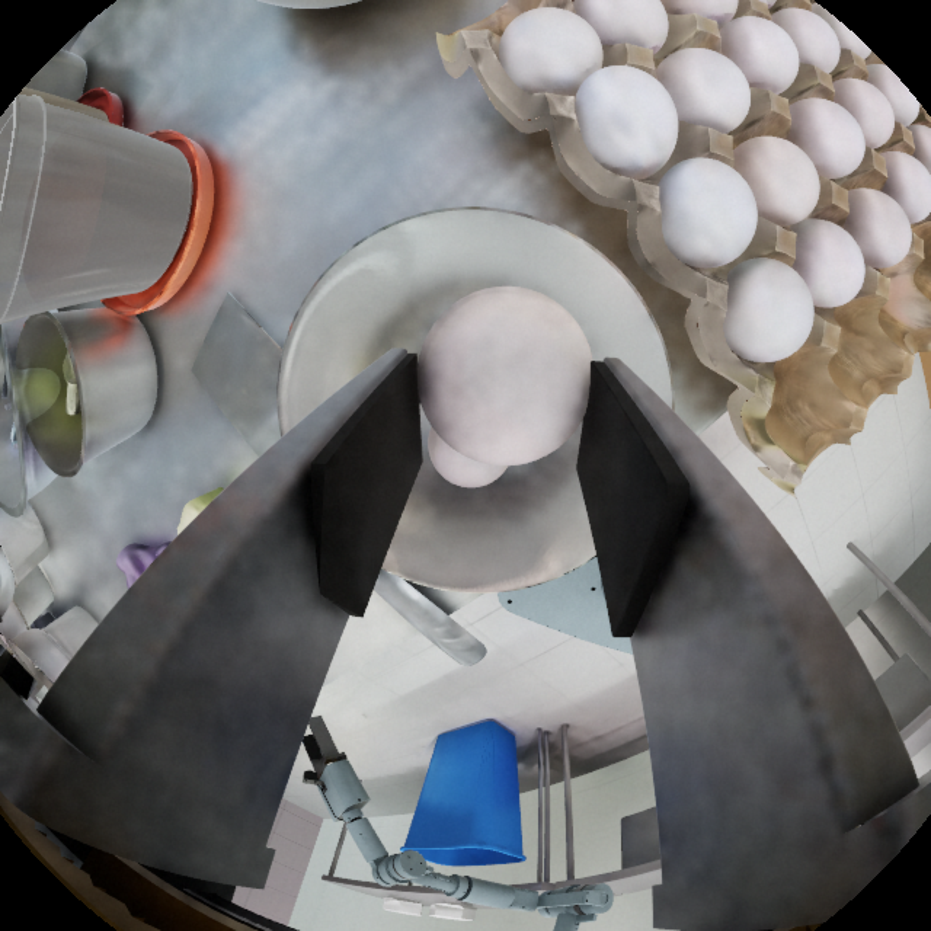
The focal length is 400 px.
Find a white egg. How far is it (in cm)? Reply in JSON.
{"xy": [533, 384], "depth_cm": 7.4}
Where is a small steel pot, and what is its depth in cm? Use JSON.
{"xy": [92, 421], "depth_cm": 18.6}
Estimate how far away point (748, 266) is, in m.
0.119
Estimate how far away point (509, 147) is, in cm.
17.4
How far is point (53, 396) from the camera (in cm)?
21.3
